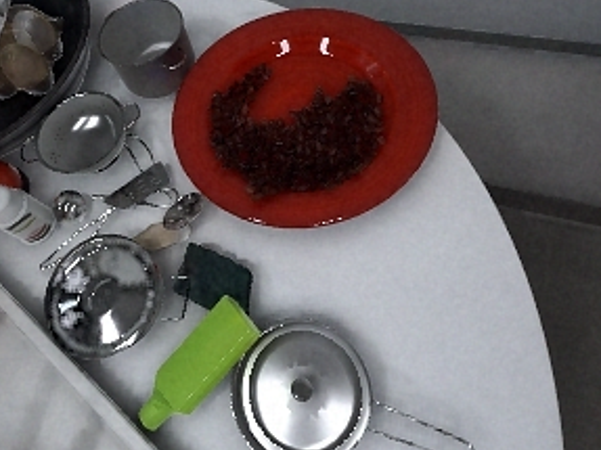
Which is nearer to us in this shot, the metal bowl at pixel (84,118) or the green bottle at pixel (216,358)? the green bottle
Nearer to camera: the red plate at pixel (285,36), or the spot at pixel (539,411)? the spot at pixel (539,411)
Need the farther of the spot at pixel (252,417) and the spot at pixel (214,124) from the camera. the spot at pixel (214,124)
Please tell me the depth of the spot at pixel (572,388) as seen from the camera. around 104 cm
